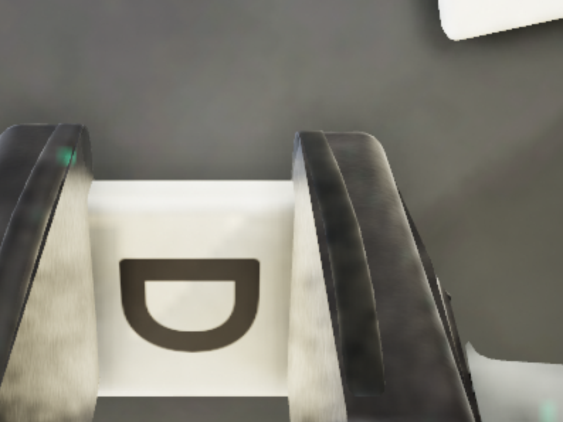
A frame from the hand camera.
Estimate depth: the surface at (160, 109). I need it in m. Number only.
0.104

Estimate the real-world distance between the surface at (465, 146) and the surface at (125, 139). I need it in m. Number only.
0.037

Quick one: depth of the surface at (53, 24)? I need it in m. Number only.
0.099

